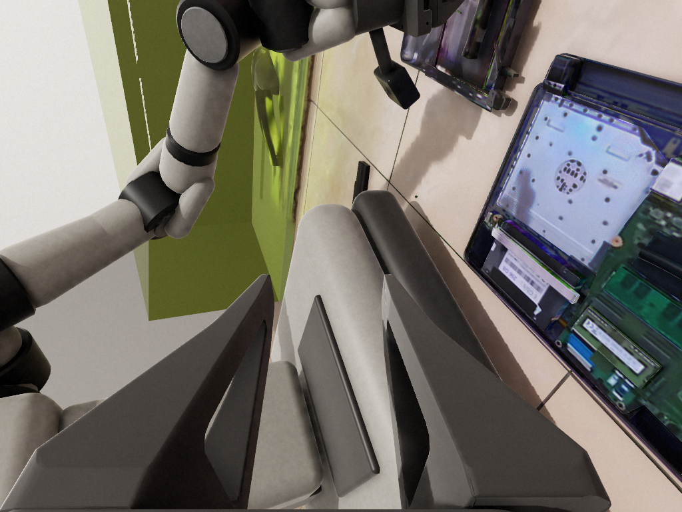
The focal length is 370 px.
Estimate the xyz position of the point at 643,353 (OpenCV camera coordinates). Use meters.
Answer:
(0.231, 0.074, 0.285)

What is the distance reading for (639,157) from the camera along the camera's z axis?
0.29 meters

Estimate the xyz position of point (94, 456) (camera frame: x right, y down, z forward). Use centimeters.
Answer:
(-3.5, 2.9, 5.4)

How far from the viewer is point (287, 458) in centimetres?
44.6

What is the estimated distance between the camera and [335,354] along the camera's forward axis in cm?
41.0

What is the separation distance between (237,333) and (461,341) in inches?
14.16

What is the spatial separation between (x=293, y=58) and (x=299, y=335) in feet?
1.22

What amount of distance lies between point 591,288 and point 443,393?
0.33m

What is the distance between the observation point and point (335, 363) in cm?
40.8

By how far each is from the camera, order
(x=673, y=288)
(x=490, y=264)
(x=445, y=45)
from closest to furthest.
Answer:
(x=673, y=288), (x=490, y=264), (x=445, y=45)

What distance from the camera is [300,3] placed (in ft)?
1.08

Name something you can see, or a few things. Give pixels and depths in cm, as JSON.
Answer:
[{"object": "thin whitish bar", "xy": [539, 269], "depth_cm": 36.0}, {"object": "memory stick", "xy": [603, 337], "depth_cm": 31.2}]

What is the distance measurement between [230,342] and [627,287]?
0.33 meters

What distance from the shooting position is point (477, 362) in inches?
2.96

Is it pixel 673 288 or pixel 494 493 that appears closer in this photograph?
pixel 494 493

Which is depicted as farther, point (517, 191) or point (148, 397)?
point (517, 191)

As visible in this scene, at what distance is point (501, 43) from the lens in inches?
15.60

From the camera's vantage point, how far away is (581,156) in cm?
32.7
